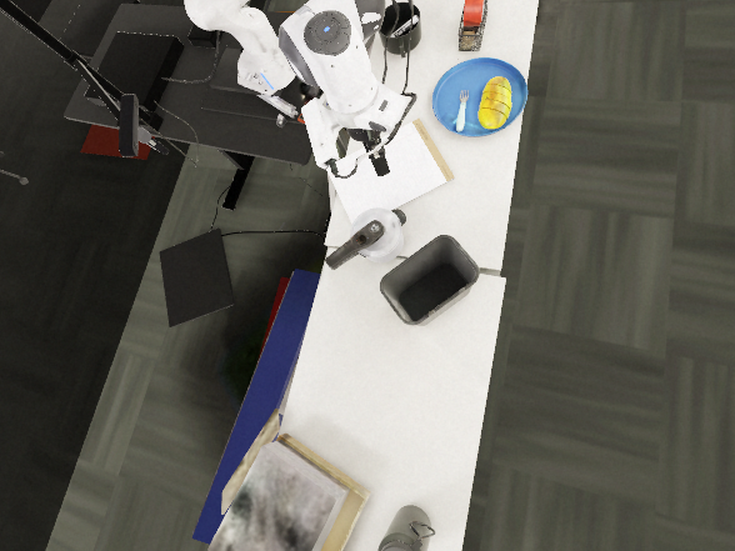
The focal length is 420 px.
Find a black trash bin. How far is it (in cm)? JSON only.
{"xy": [436, 274], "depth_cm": 104.8}
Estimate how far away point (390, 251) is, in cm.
100.4
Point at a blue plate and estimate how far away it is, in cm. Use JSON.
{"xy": [449, 105], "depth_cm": 117.1}
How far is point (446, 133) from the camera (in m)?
1.15
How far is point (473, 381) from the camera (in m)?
0.96
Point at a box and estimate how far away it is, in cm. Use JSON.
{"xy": [354, 509], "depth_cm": 94.5}
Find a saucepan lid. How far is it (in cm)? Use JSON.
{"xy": [373, 224], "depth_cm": 101.7}
